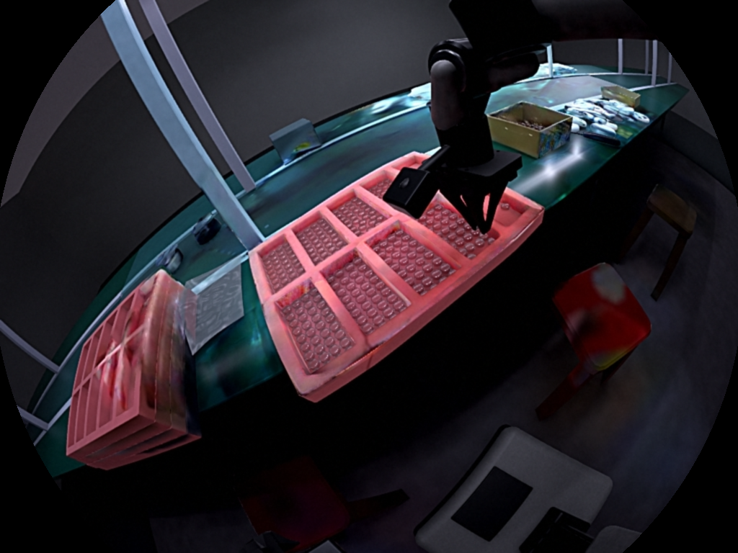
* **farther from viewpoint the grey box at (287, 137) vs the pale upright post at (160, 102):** grey box
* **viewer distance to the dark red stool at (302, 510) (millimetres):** 418
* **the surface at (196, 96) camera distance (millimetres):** 481
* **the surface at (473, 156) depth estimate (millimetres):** 221
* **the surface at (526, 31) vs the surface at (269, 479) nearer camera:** surface at (526, 31)
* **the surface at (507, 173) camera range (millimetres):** 230
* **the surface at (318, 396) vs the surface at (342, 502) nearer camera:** surface at (318, 396)
